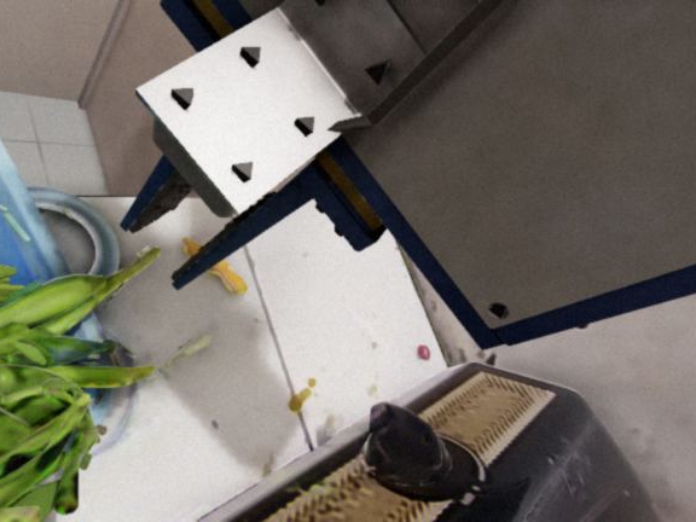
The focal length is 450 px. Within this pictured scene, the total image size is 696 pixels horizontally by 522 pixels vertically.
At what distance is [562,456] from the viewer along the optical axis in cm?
25.6

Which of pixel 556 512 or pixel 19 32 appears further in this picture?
pixel 19 32

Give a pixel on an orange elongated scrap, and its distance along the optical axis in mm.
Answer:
(225, 271), 286 mm

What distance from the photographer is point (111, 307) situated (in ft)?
0.768

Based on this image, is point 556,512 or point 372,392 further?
point 372,392

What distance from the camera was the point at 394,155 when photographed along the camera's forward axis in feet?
0.321

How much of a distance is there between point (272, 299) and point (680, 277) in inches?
9.87

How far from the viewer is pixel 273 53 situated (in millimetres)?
87

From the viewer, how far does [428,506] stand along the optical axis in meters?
0.201

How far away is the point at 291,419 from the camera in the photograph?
28.3cm

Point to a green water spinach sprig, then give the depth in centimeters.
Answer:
[45, 301], 17.9 centimeters

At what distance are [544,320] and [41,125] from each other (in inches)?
50.52

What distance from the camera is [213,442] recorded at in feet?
0.799

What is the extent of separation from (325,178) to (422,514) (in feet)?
0.519

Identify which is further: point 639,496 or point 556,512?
point 639,496

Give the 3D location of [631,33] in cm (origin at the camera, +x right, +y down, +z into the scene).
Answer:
(4.2, -3.4, 7.2)

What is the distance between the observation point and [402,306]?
40.6 centimetres

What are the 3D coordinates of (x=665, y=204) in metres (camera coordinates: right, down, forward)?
(0.054, -0.010, 0.082)

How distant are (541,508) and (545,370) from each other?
0.155m
